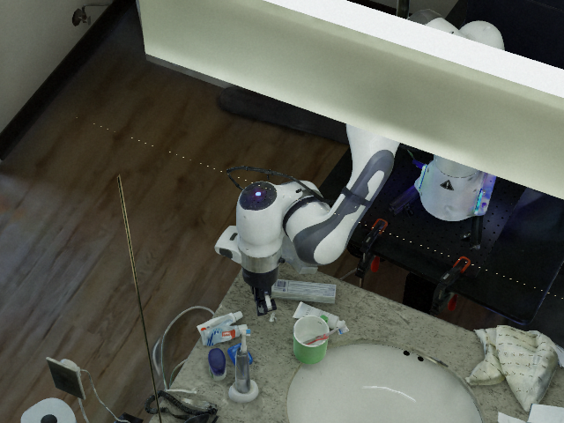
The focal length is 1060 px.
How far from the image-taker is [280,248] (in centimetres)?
205.3

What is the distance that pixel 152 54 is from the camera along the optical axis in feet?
3.861

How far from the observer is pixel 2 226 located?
3551 mm

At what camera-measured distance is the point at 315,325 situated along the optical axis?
2.274 m

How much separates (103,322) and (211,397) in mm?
1176

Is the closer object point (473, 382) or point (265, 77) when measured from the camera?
point (265, 77)

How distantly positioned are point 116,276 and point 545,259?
1.487m

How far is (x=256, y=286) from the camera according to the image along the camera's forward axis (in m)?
2.107

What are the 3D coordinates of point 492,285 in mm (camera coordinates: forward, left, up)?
(2458, -487, -173)

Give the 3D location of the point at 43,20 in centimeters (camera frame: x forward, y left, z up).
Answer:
(367.3, 82.4, 66.0)

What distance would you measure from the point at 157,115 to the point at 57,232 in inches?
23.78

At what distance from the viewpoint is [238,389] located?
2195 mm

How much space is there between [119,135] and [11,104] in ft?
1.271

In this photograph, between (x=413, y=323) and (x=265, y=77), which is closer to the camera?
(x=265, y=77)

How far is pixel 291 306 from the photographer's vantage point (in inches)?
93.16

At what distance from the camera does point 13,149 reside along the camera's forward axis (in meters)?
3.756

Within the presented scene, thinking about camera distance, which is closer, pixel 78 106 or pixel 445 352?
pixel 445 352

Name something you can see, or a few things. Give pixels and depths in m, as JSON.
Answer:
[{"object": "long white toothpaste box", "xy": [326, 290], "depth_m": 2.357}, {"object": "electric toothbrush", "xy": [240, 366], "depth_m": 2.119}, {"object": "patterned cloth", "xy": [517, 360], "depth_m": 2.233}, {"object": "small white tube", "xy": [226, 318], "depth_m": 2.320}]
